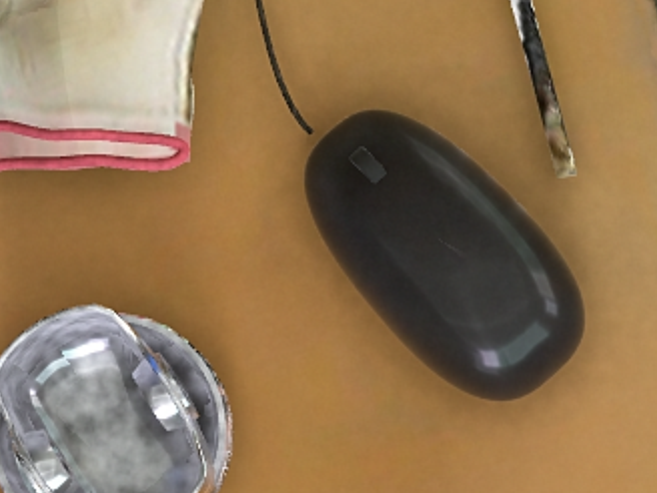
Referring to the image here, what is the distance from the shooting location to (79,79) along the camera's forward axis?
37.12 inches

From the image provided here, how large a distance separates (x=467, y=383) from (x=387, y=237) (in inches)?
2.15

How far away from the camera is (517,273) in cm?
91.4

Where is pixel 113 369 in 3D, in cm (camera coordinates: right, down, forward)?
(-7.2, 4.1, 94.8)

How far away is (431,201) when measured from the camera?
0.92 metres

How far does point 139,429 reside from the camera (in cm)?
94.4

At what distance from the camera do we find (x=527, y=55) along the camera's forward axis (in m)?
0.96

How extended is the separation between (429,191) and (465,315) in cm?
4.3

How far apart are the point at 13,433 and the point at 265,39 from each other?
0.16 metres

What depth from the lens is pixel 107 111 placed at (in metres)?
0.94

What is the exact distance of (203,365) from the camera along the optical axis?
93.6 cm

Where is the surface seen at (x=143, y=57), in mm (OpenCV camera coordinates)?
(-62, -63, 948)

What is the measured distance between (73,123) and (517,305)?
16.0 centimetres

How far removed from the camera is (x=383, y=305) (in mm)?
929
